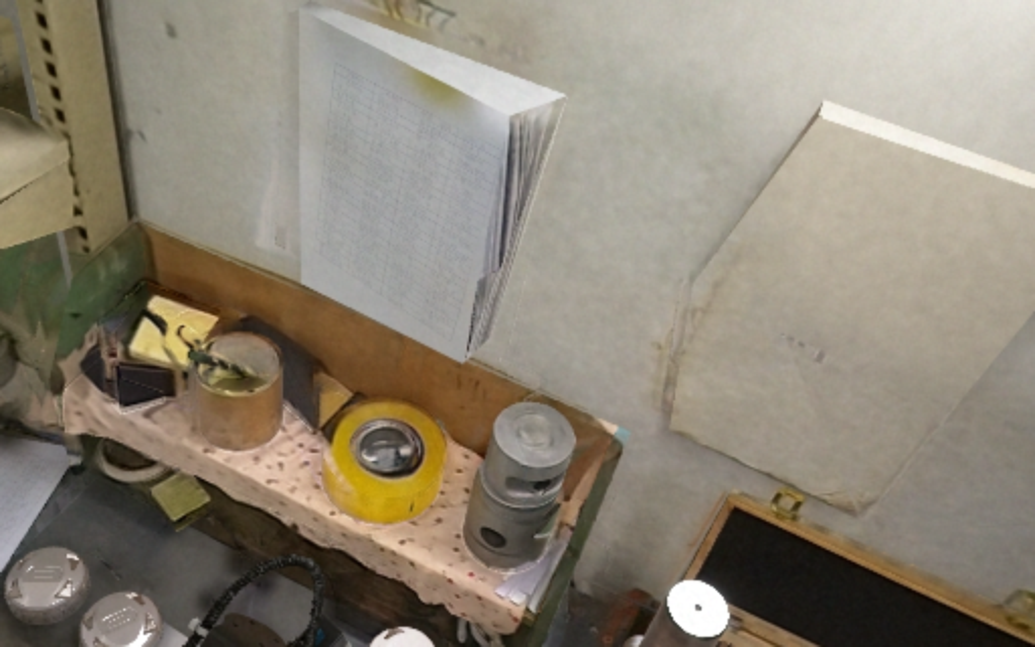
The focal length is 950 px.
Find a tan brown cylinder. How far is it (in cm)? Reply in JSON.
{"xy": [243, 417], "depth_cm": 99.2}
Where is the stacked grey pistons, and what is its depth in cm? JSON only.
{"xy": [532, 455], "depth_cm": 87.5}
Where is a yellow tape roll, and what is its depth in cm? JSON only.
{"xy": [403, 476], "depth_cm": 98.4}
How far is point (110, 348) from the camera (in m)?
1.105
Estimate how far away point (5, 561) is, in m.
1.066
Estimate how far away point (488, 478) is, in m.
0.917
